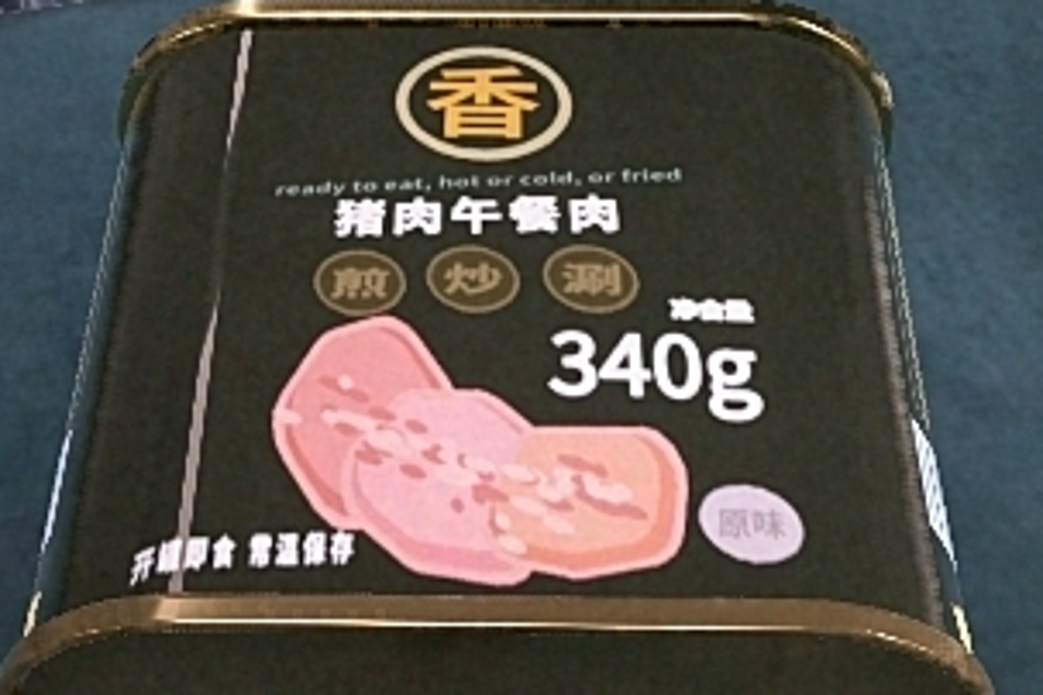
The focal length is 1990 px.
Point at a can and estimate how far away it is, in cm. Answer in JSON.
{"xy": [342, 321], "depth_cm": 20.8}
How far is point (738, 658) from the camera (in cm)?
18.9
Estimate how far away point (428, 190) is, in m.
0.220
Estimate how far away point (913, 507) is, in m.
0.197
